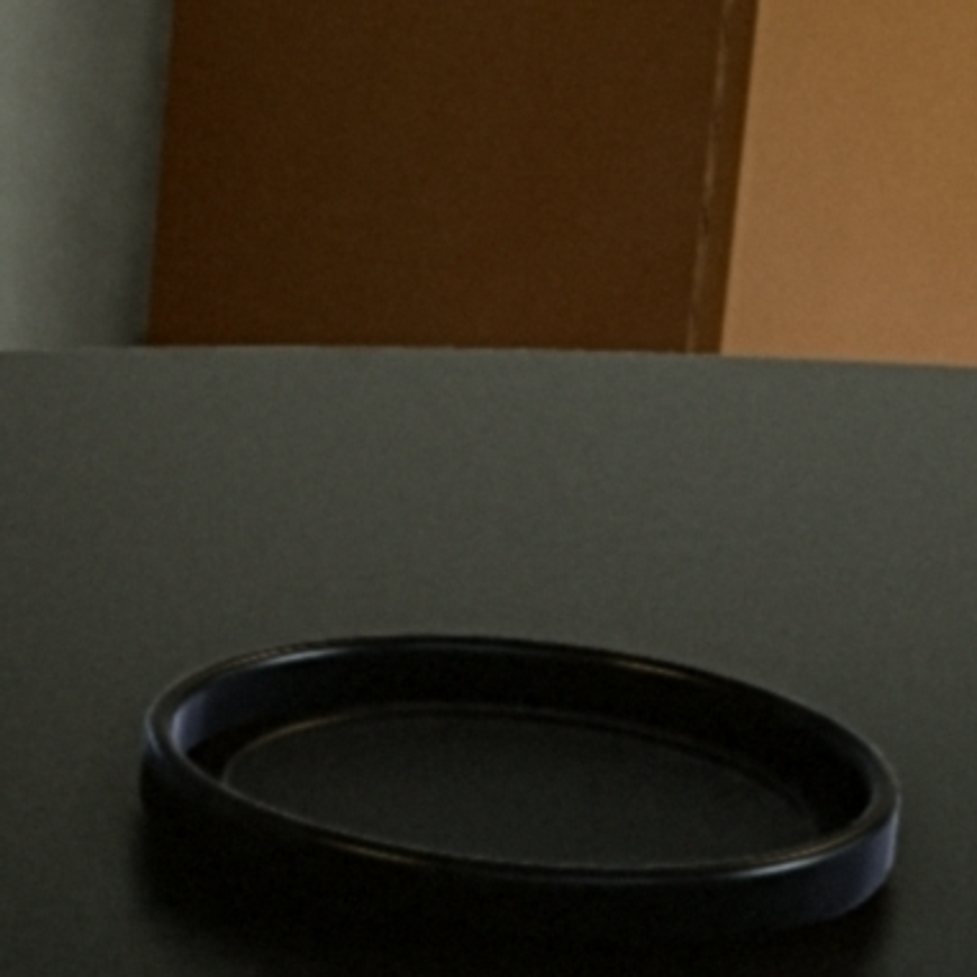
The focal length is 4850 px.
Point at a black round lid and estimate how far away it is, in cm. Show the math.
Position in the image: (703, 791)
Edges: (141, 759), (894, 827)
Size in the image = √((894 - 141)² + (827 - 759)²) = 756 px
Actual size ≈ 7.9 cm
Distance = focal length × actual size / size in the image = 4850 × 7.9 / 756 = 50.7 cm
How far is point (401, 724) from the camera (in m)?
0.549
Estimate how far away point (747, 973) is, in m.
0.489
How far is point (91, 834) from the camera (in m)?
0.508
